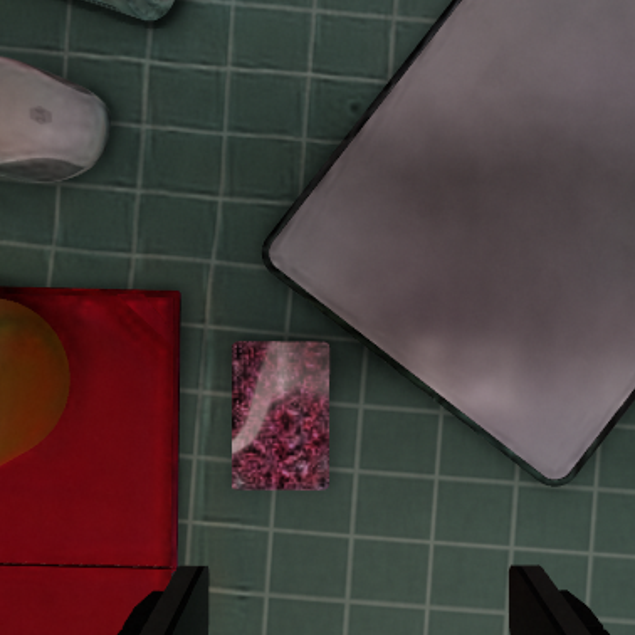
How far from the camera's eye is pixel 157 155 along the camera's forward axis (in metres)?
0.238

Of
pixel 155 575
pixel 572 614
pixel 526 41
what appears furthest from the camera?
pixel 155 575

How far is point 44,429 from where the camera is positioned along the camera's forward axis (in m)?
0.241

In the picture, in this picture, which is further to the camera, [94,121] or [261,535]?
[261,535]

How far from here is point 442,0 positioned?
0.722 feet

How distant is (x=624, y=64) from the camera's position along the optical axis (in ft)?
0.705

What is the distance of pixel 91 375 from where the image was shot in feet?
0.817

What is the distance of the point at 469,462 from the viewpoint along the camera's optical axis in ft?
0.815

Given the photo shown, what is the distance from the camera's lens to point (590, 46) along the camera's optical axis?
0.215 metres

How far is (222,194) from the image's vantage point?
23.8 centimetres

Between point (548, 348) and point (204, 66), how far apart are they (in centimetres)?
26.2

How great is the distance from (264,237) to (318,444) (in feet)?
0.412

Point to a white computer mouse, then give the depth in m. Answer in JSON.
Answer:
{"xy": [46, 111], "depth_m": 0.208}

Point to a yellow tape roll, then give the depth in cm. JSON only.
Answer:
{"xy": [26, 370], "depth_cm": 21.6}

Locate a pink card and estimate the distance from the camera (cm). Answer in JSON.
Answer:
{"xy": [272, 419], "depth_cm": 24.8}

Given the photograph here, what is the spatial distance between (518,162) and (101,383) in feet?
0.901

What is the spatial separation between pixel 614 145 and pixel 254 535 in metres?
0.312

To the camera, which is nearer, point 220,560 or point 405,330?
point 405,330

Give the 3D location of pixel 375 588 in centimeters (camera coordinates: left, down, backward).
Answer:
(-3.6, 15.7, -25.9)

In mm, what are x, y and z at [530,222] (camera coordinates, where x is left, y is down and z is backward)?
(-125, -58, -227)
